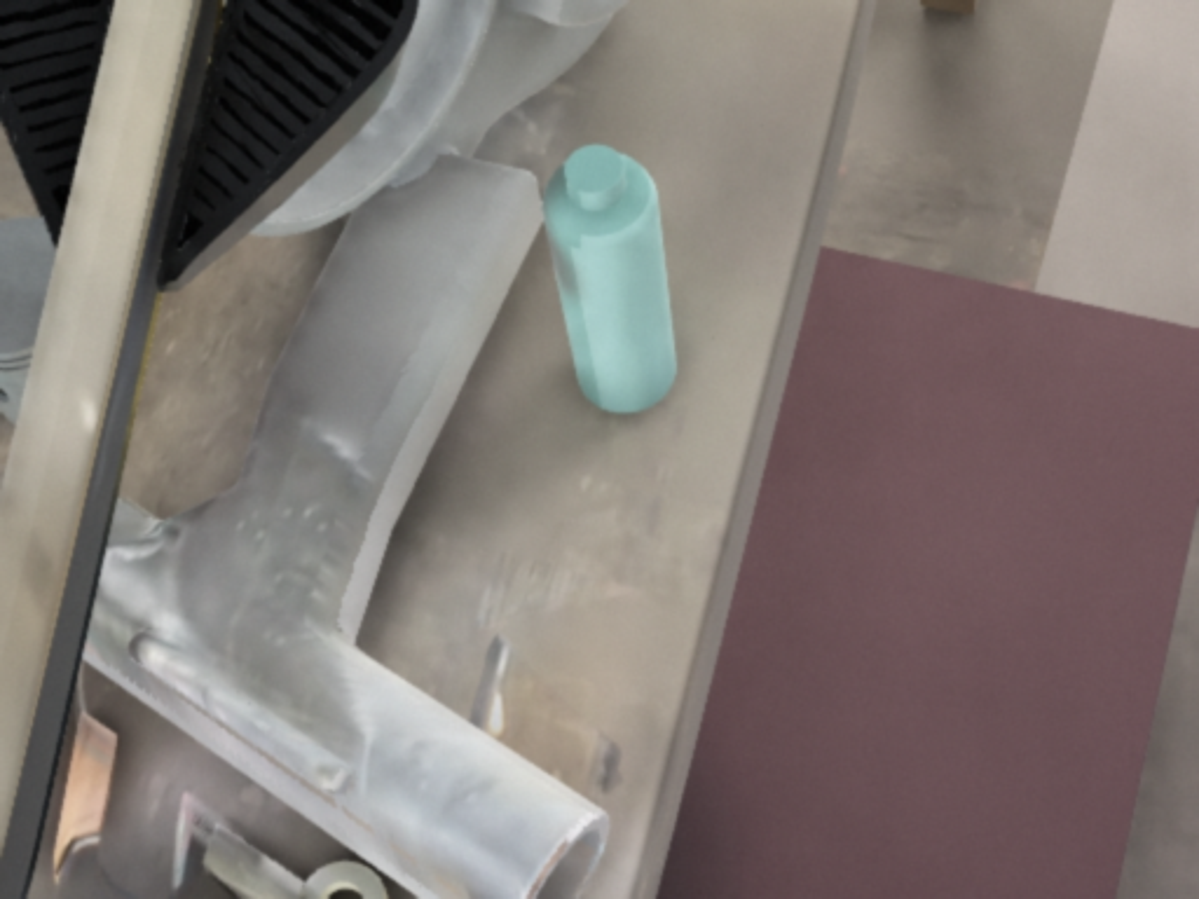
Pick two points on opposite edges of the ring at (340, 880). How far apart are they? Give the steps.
Real size ~ 2.3 cm
Edge pixels: (307, 880), (381, 880)
Size in the image = 381 - 307 = 74 px
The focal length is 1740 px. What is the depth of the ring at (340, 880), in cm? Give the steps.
Distance from the camera = focal length * real size / size in the image = 1740 * 2.3 / 74 = 54.1 cm
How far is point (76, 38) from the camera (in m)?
0.25
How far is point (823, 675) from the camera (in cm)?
106.5
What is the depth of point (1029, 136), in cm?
149.6
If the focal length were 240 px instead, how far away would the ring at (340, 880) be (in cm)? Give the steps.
Distance from the camera = focal length * real size / size in the image = 240 * 2.3 / 74 = 7.5 cm
